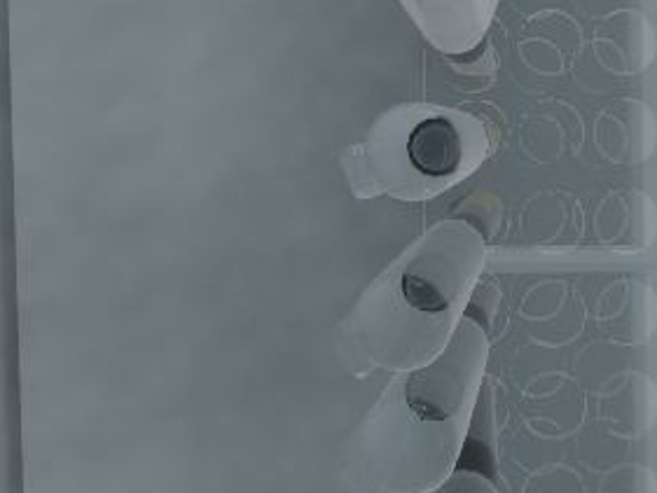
> From this vantage point, how far off is the spot at pixel (x=349, y=195)?
a) 148 millimeters b) 386 millimeters c) 623 millimeters d) 239 millimeters
d
> Give me the depth of the standing pen at pixel (x=405, y=293).
a) 166 millimeters b) 97 millimeters c) 286 millimeters
b
> How far does the camera sit from the spot at pixel (x=8, y=297)?
a) 449 millimeters b) 800 millimeters c) 253 millimeters d) 142 millimeters
c
> Camera distance of the spot at pixel (x=141, y=75)?
a) 245 millimeters b) 131 millimeters
a
> How far is the spot at pixel (x=225, y=442) from where the picture was taken?
a) 483 millimeters b) 248 millimeters
b
